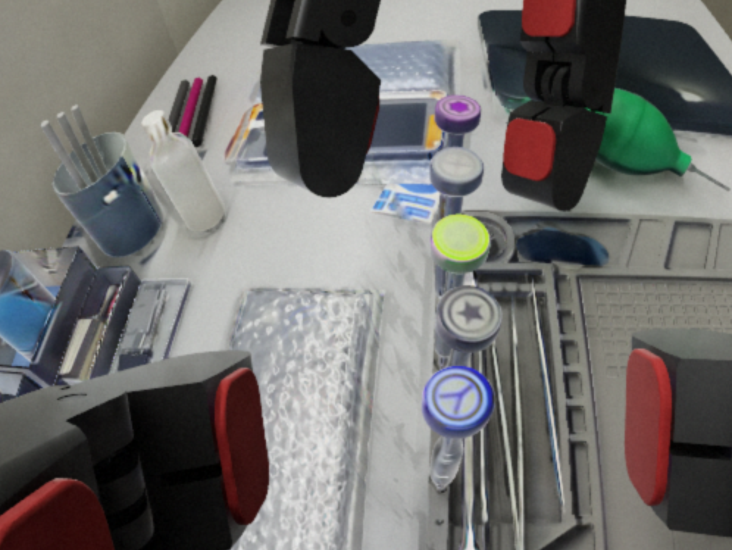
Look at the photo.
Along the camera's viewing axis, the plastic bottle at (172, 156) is 318 mm out.
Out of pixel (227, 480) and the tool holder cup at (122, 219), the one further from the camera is the tool holder cup at (122, 219).
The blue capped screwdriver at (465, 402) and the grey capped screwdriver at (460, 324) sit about 24 mm from each other.
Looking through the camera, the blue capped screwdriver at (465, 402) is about 132 mm away.
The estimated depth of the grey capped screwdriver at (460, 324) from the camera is 146 mm.
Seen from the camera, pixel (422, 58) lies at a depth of 461 mm.
